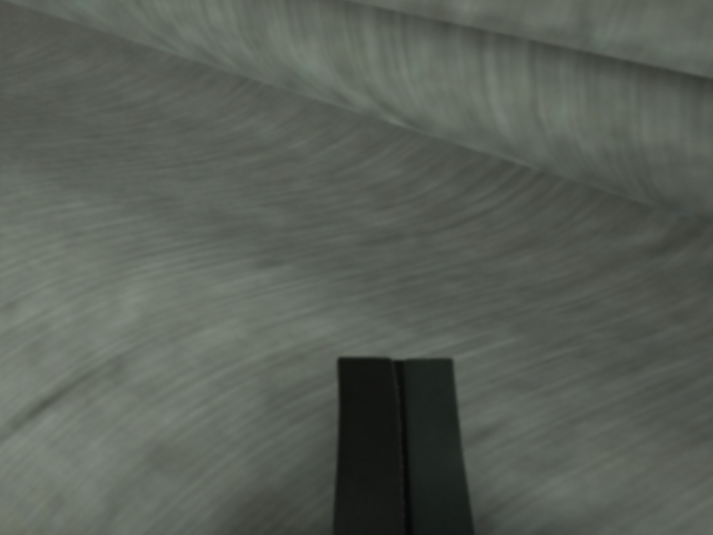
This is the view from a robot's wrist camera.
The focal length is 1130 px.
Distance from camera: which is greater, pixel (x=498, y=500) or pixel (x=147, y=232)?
pixel (x=147, y=232)
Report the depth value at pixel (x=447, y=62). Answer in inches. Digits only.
5.0
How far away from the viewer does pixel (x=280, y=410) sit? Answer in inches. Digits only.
5.9
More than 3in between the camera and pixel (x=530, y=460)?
Yep.
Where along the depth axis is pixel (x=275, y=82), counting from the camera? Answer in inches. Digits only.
6.4
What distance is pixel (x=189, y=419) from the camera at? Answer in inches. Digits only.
5.9
